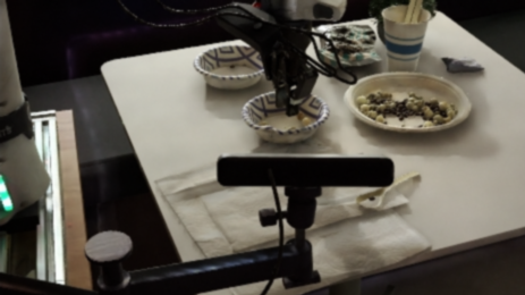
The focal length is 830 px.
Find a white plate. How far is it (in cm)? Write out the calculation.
Position in the image: (428, 82)
Endpoints: (344, 102), (471, 102)
Apparent size = 471 - 344 = 127 px
Actual size ≈ 22.4 cm
Distance from the camera = focal length · actual size / apparent size = 830 · 22.4 / 127 = 146.4 cm
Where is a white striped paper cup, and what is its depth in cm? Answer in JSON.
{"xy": [399, 51], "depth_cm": 157.1}
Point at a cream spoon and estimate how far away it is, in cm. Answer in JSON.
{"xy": [401, 178], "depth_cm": 129.1}
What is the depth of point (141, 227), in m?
1.986
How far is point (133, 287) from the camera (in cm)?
76.6
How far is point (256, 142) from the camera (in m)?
1.401
